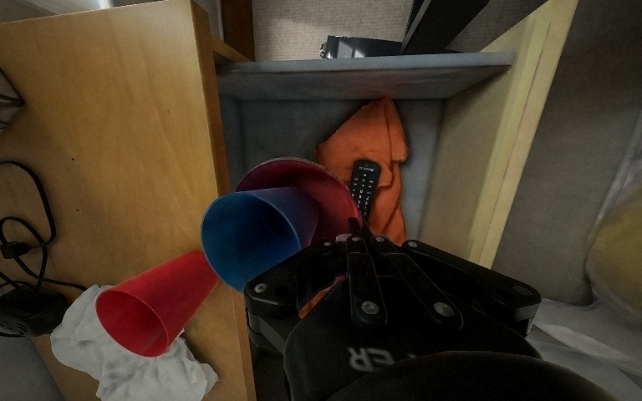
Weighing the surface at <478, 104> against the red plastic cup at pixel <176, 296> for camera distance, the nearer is the red plastic cup at pixel <176, 296>.
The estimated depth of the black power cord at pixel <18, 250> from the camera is 288 mm.
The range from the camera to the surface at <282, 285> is 82 mm.
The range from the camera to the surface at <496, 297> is 77 mm.
